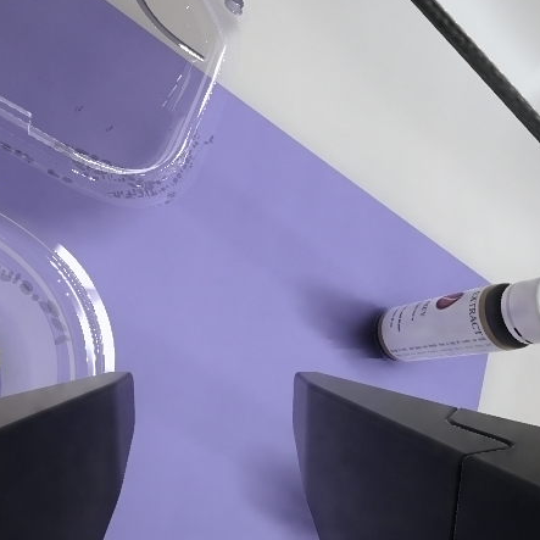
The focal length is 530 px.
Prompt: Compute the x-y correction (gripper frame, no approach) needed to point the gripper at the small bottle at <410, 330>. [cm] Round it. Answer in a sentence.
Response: Move the gripper 8 cm right and 4 cm down.

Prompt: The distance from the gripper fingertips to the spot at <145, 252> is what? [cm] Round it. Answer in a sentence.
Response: That's about 11 cm.

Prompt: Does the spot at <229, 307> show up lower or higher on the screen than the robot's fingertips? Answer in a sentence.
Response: In the photo, the spot at <229, 307> appears higher than the robot's fingertips.

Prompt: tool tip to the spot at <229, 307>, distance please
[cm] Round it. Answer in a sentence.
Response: It's 12 cm.

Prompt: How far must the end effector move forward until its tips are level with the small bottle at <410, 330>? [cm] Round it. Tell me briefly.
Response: Approximately 12 cm.

